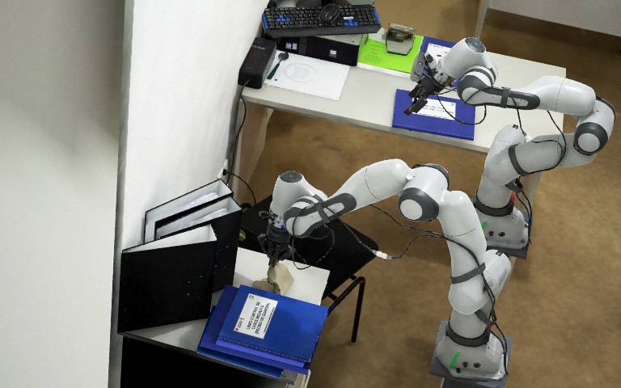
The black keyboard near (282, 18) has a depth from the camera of 5.46 m.
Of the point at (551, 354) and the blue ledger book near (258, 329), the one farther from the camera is the point at (551, 354).
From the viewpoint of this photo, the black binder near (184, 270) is 4.32 m away.
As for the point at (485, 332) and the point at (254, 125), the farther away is the point at (254, 125).
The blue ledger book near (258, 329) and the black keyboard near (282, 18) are 1.54 m apart.
